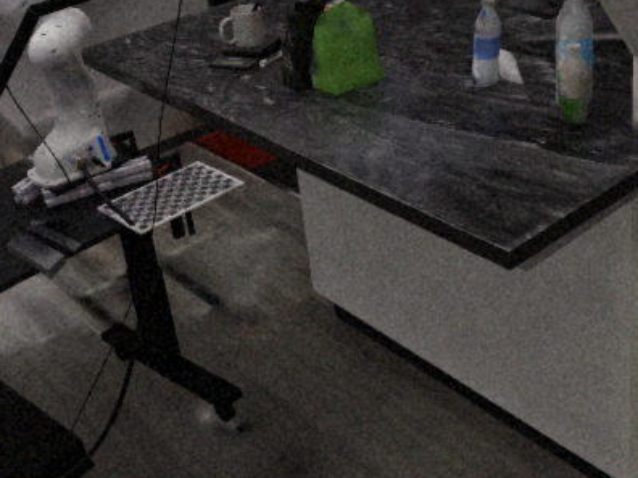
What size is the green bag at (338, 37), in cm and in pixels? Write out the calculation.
Physical size ≈ 20.6 cm
Endpoints: (332, 6), (350, 89)
Size in the image = √((350 - 332)² + (89 - 6)²) = 85 px
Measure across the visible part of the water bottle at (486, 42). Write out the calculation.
Physical size ≈ 18.9 cm
Endpoints: (484, 86), (488, 8)
Size in the image = √((488 - 484)² + (86 - 8)²) = 78 px
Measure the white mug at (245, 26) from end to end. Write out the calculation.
Physical size ≈ 11.5 cm
Endpoints: (219, 26), (262, 26)
Size in the image = 262 - 219 = 43 px
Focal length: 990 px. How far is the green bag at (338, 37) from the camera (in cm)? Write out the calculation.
Depth = focal length × physical size / size in the image = 990 × 20.6 / 85 = 239.9 cm
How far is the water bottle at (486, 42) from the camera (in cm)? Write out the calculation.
Depth = focal length × physical size / size in the image = 990 × 18.9 / 78 = 239.9 cm
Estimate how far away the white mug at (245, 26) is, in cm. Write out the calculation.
Depth = focal length × physical size / size in the image = 990 × 11.5 / 43 = 264.8 cm
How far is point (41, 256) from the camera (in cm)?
218.7
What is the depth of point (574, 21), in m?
2.12
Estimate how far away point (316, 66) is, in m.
2.36
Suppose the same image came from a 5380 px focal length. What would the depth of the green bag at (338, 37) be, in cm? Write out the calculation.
Depth = focal length × physical size / size in the image = 5380 × 20.6 / 85 = 1303.9 cm
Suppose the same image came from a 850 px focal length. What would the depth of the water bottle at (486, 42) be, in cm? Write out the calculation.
Depth = focal length × physical size / size in the image = 850 × 18.9 / 78 = 206.0 cm
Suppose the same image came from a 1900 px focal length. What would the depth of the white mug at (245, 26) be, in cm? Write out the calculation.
Depth = focal length × physical size / size in the image = 1900 × 11.5 / 43 = 508.1 cm
